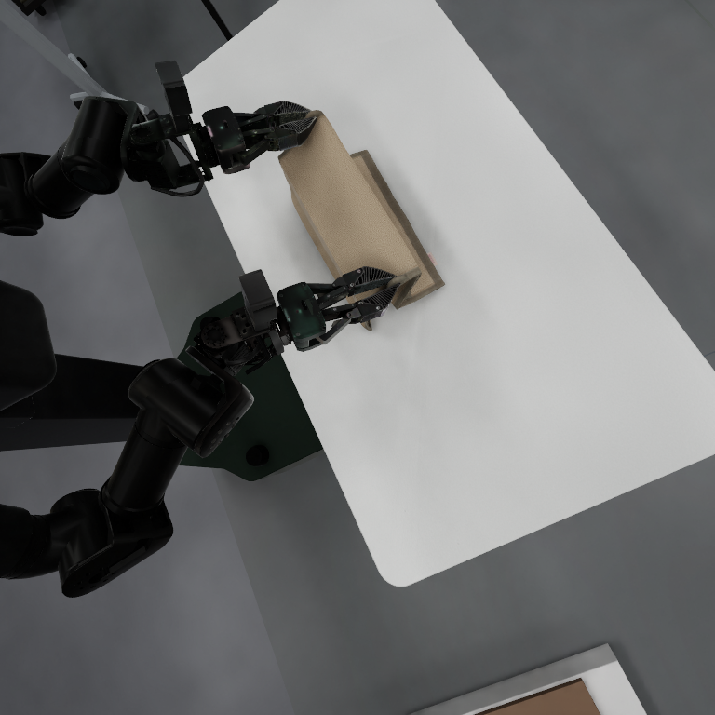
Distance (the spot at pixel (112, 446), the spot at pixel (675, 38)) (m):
2.75
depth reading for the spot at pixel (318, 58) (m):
0.85
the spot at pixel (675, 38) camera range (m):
1.40
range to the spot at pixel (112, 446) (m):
1.83
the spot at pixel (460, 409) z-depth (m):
0.67
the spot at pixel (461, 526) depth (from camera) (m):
0.65
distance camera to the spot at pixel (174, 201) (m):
1.94
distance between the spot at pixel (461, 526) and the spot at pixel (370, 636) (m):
1.04
